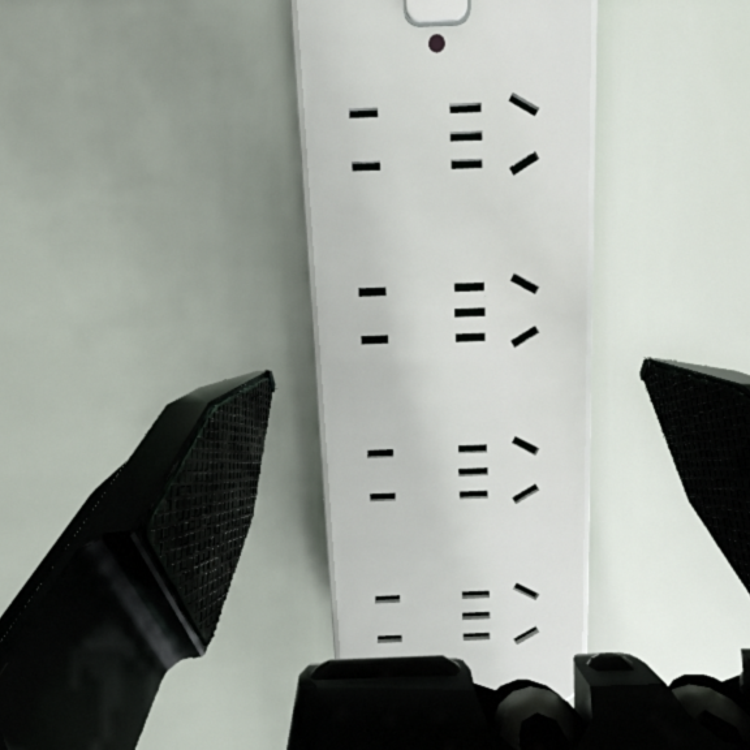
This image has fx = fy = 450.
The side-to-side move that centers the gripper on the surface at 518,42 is 1.5 cm right.
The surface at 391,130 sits 5.6 cm from the gripper's fingertips.
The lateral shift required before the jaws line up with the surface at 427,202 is 0.5 cm left.
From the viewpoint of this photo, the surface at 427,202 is 10.5 cm away.
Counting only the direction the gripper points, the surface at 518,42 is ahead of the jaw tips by 3.7 cm.
